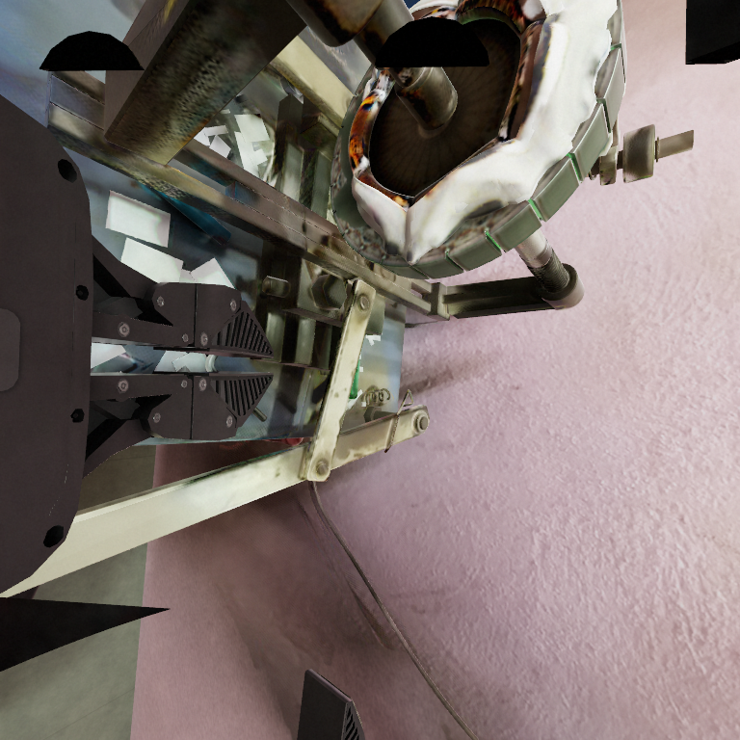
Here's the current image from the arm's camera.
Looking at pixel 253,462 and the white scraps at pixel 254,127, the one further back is the white scraps at pixel 254,127.
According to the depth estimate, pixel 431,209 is 99 mm from the camera.
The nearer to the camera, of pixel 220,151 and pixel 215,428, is pixel 215,428.
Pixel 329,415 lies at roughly 219 mm from the camera.
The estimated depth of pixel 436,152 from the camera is 113 mm.
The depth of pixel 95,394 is 89 mm.
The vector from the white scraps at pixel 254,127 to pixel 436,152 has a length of 169 mm.
